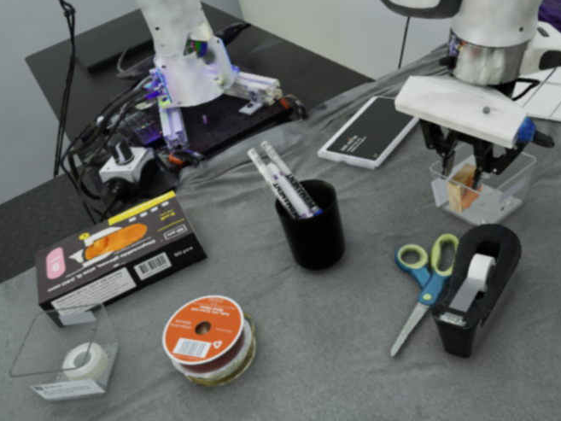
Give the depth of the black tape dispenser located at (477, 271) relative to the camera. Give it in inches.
24.5in
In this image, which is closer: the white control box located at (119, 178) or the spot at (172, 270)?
the spot at (172, 270)
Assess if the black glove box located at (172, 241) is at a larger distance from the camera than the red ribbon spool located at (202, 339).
yes
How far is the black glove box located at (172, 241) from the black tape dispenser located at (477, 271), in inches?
16.7in
